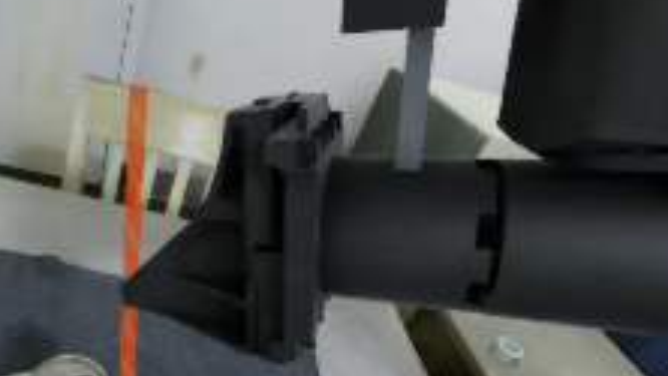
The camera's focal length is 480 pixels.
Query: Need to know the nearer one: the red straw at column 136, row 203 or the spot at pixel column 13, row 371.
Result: red straw at column 136, row 203
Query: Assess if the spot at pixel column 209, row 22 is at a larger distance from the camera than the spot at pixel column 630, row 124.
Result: yep
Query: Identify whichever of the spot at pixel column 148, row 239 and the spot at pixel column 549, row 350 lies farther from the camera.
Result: spot at pixel column 549, row 350
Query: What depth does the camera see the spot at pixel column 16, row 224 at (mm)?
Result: 572
